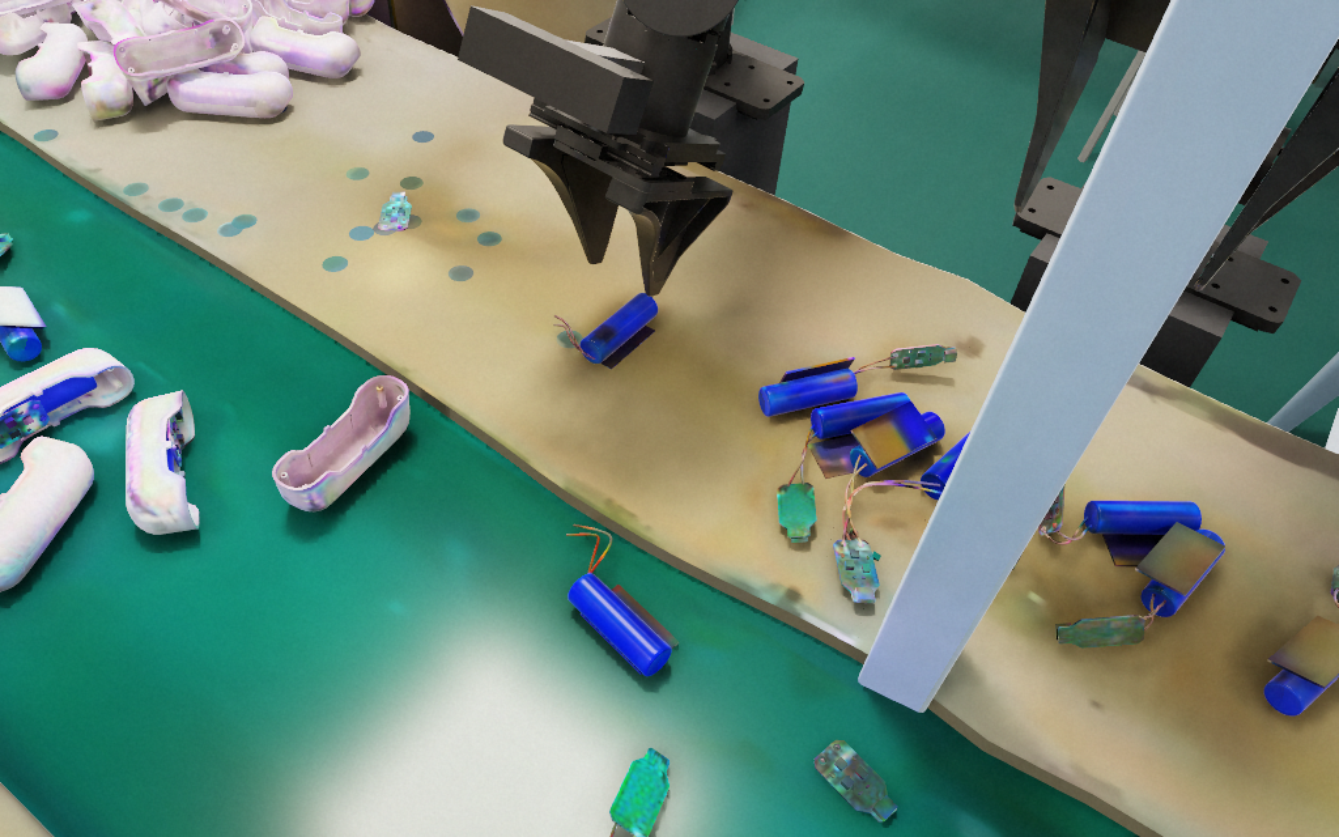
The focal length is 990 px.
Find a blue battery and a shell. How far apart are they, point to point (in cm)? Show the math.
Blue battery: at (625, 326), depth ≈ 62.3 cm
Shell: at (101, 375), depth ≈ 59.9 cm
Difference in the image plane ≈ 31.6 cm
Depth difference = 62.3 − 59.9 = 2.4 cm
Total distance = √(difference in the image plane² + depth difference²) = √(31.6² + 2.4²) = 31.7 cm
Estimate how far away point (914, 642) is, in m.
0.452
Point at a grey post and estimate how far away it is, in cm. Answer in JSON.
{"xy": [1224, 120], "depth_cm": 24.4}
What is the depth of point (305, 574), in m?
0.519
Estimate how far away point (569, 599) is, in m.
0.507
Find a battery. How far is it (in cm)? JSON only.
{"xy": [1182, 574], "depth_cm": 51.6}
